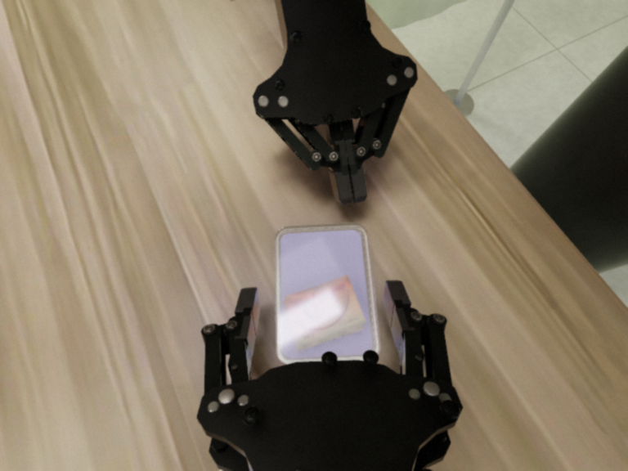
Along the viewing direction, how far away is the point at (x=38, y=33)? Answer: The depth is 29.8 centimetres.
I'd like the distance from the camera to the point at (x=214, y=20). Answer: Close to 30.0 centimetres.
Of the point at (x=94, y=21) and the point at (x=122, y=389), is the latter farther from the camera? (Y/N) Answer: N.
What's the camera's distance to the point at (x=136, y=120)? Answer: It's 26.3 centimetres away.
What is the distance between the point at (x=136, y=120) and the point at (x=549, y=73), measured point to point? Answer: Somewhere around 144.7 centimetres.
